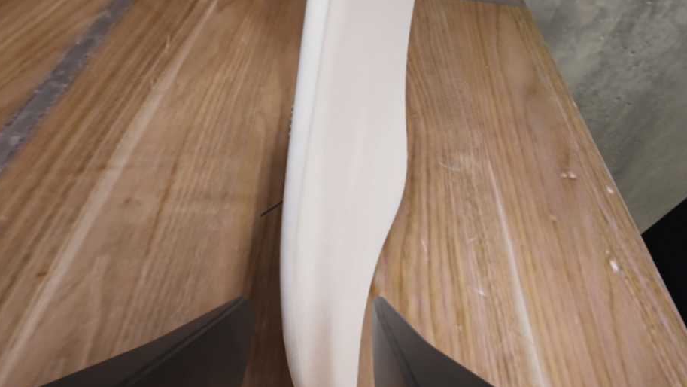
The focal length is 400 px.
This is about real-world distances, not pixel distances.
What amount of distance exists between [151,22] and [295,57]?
0.504 ft

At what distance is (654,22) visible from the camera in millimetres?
764

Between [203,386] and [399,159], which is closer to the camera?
[203,386]

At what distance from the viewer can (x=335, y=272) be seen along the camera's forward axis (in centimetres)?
18.0

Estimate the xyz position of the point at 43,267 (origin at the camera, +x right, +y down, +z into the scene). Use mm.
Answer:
(-176, 43, 237)

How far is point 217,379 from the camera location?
0.266 ft

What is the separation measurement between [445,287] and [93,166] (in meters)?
0.258

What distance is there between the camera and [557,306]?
10.06 inches

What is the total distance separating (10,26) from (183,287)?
1.102 feet

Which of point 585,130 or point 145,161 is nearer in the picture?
point 145,161

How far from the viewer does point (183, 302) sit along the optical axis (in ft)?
0.764

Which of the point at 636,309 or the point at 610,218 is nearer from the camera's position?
the point at 636,309

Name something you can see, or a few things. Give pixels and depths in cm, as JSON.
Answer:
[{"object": "white plate", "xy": [358, 159], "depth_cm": 21.1}]

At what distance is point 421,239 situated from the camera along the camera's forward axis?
0.910ft

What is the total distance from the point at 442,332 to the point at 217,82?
281mm

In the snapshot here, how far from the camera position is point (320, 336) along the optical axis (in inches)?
5.67

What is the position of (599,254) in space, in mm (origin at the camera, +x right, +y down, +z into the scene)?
(185, 44, 285)

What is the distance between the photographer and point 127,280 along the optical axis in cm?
23.8
